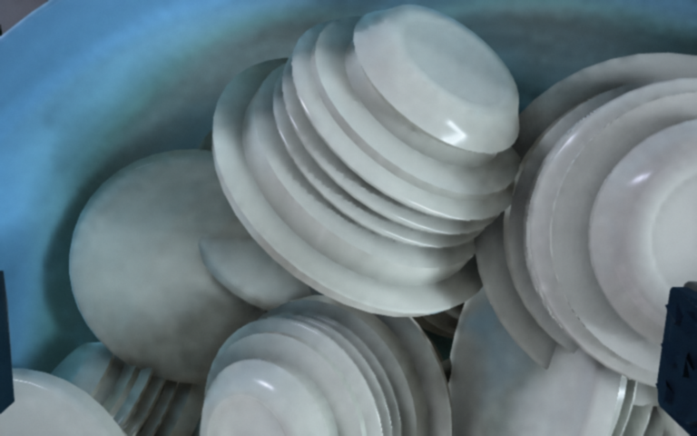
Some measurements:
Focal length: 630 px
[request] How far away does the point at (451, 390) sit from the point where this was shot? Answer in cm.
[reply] About 20.9 cm from the camera.
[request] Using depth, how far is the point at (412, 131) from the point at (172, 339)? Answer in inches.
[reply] I'd say 5.0 in.
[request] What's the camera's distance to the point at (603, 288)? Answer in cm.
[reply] Looks like 12.2 cm.
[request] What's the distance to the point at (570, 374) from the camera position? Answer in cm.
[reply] The depth is 14.8 cm.
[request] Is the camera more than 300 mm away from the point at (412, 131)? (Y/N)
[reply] N
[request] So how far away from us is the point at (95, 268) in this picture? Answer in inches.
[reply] The camera is 8.2 in from the point at (95, 268).
